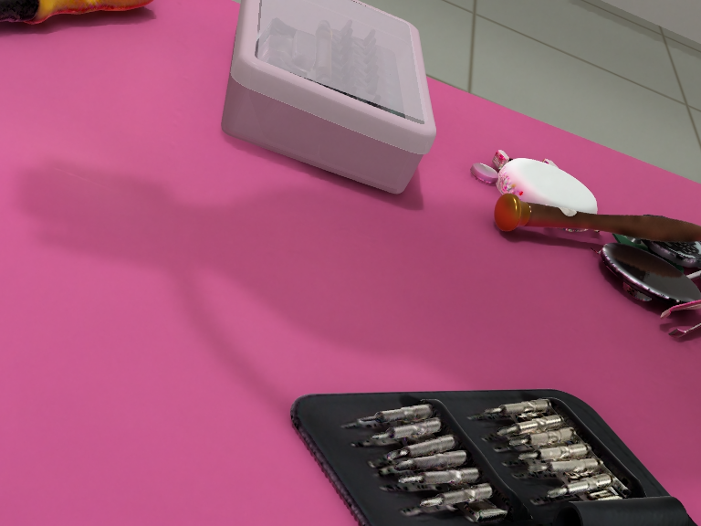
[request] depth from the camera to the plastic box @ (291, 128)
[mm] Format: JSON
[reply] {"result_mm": 476}
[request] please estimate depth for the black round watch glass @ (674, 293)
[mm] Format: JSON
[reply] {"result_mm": 501}
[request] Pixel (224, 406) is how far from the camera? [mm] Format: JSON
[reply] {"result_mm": 346}
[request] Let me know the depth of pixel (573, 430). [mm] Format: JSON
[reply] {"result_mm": 387}
